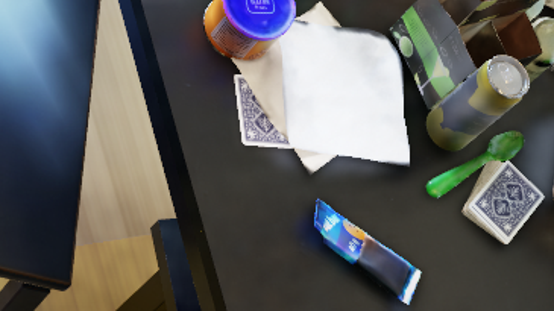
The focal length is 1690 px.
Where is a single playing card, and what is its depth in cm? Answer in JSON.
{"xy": [254, 120], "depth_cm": 189.5}
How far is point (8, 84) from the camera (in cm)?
210.4
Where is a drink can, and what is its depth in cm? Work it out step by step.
Pixel: (475, 113)
Endpoints: (461, 84), (494, 121)
Size in the image = sqrt((494 - 461)^2 + (121 - 84)^2) = 50 px
Actual size ≈ 5.7 cm
Distance from the camera = focal length * actual size / size in the image = 1690 * 5.7 / 50 = 192.7 cm
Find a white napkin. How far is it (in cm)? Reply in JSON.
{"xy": [360, 109], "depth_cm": 195.5}
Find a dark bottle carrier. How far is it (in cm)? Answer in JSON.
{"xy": [487, 3], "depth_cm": 190.3}
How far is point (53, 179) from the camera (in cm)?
207.3
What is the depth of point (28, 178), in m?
2.058
